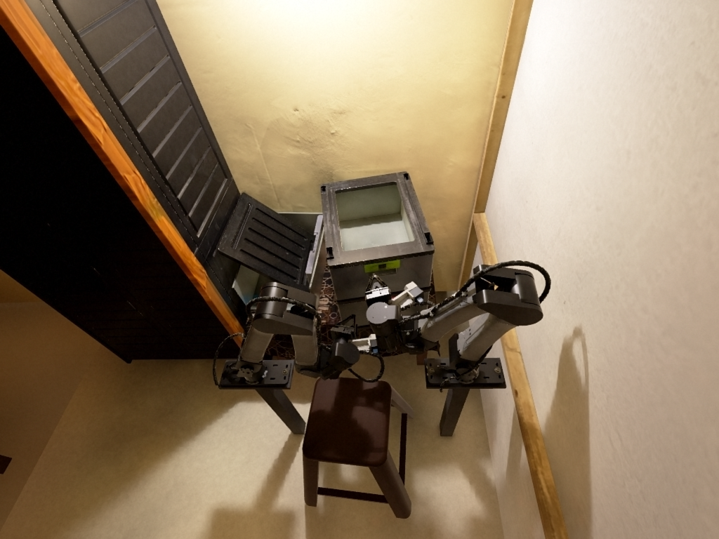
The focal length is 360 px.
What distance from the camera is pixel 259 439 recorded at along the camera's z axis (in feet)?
4.824

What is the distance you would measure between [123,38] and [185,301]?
2.689ft

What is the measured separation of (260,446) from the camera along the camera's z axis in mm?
1454

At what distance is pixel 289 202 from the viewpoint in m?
1.422

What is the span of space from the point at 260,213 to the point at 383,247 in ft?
1.943

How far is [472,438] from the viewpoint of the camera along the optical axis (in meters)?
1.396

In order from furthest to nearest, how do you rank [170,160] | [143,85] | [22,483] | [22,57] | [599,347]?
[22,483], [170,160], [143,85], [22,57], [599,347]

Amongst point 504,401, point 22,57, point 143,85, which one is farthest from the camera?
point 504,401

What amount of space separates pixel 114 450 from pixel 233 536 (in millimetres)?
645

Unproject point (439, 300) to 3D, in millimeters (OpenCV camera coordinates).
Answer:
(403, 157, 1808)

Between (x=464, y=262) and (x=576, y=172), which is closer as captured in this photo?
(x=576, y=172)

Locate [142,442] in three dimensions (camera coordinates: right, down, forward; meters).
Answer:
(-0.910, 0.725, 1.508)

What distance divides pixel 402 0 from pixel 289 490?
160.7cm

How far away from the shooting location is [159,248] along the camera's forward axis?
1.103m

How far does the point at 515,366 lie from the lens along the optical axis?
97.9 centimetres

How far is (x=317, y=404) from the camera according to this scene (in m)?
1.086

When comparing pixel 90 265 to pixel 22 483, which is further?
pixel 22 483

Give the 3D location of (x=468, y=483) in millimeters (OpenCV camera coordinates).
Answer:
(395, 777, 1304)

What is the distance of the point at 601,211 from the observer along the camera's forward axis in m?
0.601

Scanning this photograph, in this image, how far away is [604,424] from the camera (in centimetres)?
60.2

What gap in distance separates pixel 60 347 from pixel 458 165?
6.943ft

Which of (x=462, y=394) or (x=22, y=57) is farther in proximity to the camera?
(x=462, y=394)

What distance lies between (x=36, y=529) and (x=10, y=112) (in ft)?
4.916
